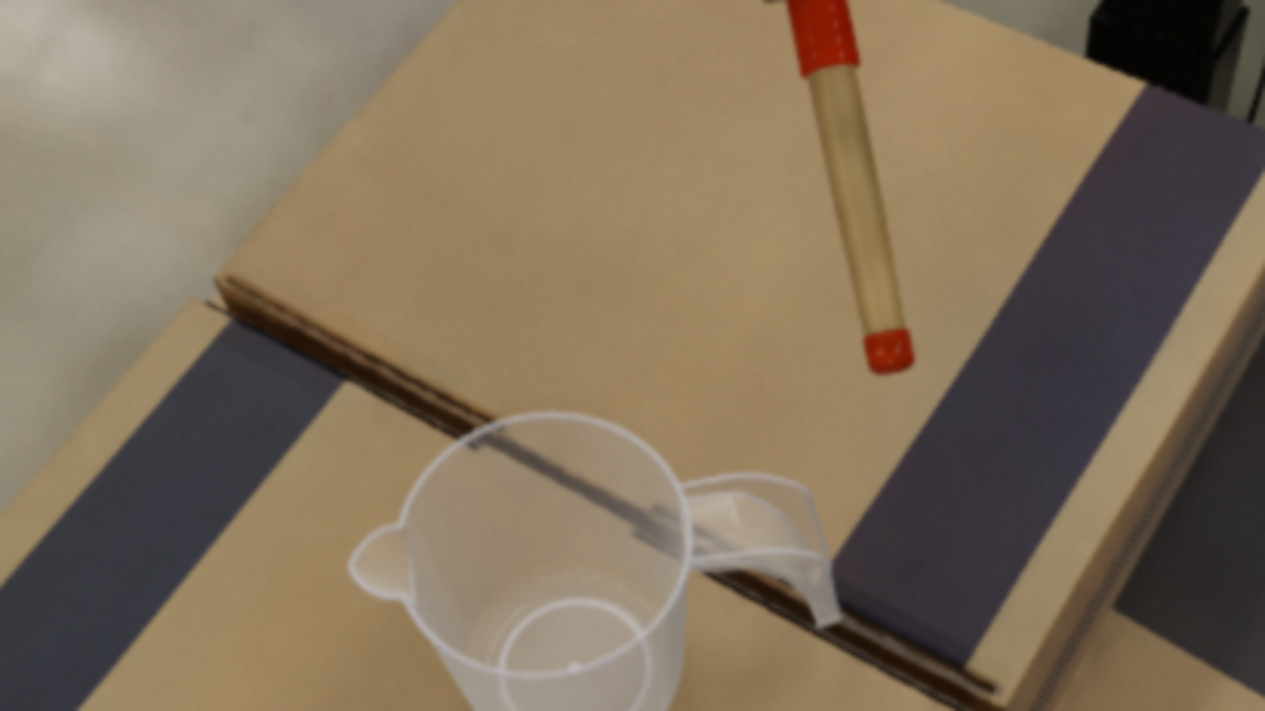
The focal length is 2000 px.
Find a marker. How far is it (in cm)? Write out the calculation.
Pixel: (884, 349)
Opposite edges: (830, 68), (892, 373)
Size in pixels = √((892 - 830)² + (373 - 68)²) = 311 px
Real size ≈ 8.4 cm
Distance from the camera = focal length × real size / size in pixels = 2000 × 8.4 / 311 = 54.0 cm
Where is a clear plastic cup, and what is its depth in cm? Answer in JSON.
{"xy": [577, 564], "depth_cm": 63.5}
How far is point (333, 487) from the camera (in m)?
0.670
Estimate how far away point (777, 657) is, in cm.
61.7
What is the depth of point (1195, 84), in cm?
112.3
